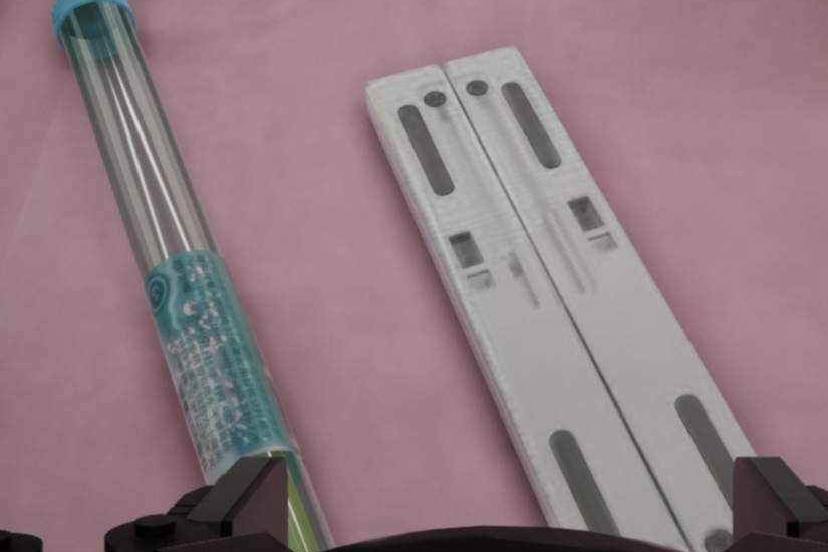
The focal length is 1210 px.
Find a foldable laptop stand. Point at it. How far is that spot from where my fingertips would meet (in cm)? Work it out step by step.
Where the fingertips would meet: at (510, 515), depth ≈ 19.6 cm
Foldable laptop stand: at (623, 391), depth ≈ 35.5 cm
Ahead = object depth - fingertip depth = 35.5 - 19.6 = 15.9 cm
Right of the fingertips ≈ 3.3 cm
Down from the fingertips ≈ 0.9 cm
Distance = √(ahead² + right² + down²) = √(15.9² + 3.3² + 0.9²) = 16.3 cm
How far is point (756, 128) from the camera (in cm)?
44.9
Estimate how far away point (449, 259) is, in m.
0.389
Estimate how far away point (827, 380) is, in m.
0.374
